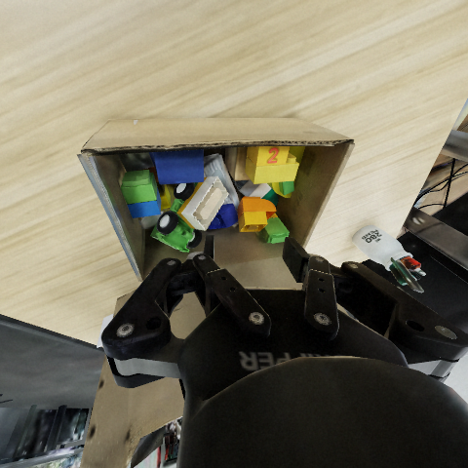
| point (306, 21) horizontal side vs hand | right |
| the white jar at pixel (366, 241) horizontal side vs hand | right |
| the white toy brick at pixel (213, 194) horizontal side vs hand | left |
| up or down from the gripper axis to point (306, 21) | up |
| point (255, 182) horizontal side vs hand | right |
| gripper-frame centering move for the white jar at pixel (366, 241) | right 12.2 inches; down 4.3 inches |
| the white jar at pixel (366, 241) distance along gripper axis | 9.0 inches |
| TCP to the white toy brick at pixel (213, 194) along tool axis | 3.2 inches |
